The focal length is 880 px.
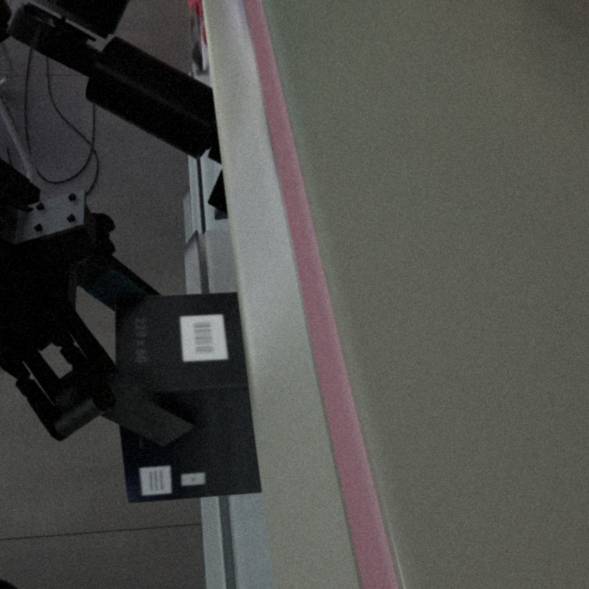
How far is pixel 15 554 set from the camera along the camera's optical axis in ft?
4.99

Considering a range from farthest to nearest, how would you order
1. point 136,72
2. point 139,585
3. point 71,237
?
point 139,585
point 136,72
point 71,237

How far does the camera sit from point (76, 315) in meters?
0.42

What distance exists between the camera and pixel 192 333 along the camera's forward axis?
484 millimetres

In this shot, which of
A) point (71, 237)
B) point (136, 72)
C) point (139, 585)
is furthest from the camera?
point (139, 585)

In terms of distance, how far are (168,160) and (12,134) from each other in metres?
0.44

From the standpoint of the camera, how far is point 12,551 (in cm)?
152.5

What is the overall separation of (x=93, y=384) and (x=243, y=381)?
88mm

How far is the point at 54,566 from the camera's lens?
150.8cm

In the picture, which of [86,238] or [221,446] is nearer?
[86,238]

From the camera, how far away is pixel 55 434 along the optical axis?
0.41 m

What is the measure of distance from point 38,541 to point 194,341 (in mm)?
1208

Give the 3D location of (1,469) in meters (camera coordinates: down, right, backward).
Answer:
(0.332, -0.557, -1.647)

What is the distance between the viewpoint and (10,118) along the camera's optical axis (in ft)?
6.81

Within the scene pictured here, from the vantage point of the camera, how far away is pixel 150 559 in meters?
1.53

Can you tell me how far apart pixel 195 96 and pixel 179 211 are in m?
1.69

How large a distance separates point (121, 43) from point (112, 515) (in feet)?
3.88

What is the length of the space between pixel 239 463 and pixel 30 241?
0.18 meters

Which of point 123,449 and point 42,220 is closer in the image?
point 42,220

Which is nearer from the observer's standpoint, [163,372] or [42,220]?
[42,220]

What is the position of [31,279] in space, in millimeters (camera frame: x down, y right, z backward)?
(-7, -121, -403)

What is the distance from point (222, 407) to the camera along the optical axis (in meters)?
0.47

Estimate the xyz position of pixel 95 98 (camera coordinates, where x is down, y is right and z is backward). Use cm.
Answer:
(-12.9, -13.1, -57.9)
